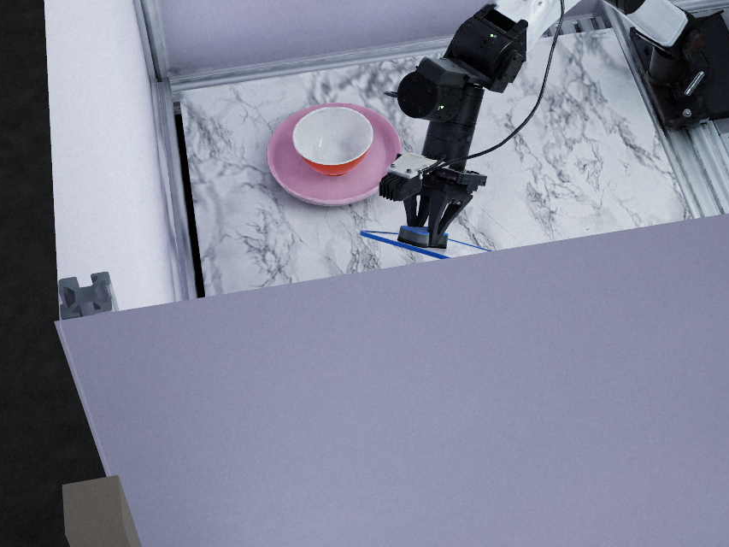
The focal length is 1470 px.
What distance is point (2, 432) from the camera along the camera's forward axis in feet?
9.28

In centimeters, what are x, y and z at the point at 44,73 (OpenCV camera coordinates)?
(-74.8, -46.7, 344.8)

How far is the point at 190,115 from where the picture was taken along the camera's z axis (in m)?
2.27

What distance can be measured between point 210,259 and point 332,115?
29.1 cm

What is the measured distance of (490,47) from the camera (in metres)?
1.77

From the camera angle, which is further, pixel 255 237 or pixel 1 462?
pixel 1 462

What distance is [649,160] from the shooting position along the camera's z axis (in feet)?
7.13

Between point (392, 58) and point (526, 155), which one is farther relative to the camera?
point (392, 58)

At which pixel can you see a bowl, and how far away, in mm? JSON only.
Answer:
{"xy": [325, 151], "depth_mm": 2192}

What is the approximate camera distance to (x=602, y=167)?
2170 millimetres

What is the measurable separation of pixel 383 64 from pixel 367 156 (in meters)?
0.20

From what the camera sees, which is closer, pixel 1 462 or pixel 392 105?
pixel 392 105

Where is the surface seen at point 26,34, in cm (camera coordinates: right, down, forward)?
(-81.0, -57.3, 353.6)

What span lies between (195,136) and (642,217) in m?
0.68

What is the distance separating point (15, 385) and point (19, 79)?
876 mm

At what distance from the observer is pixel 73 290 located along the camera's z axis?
2.838ft

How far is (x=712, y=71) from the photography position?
7.442ft

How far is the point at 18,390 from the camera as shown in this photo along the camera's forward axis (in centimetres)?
288.8
